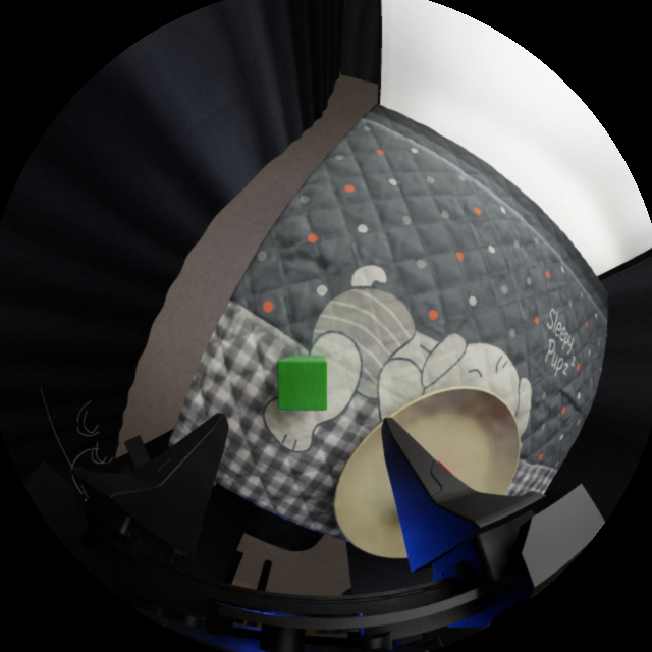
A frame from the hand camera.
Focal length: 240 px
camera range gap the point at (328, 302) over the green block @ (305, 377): 0.069 meters
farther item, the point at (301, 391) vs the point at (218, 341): the point at (218, 341)
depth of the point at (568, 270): 0.202 meters
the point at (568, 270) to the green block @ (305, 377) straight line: 0.384 meters
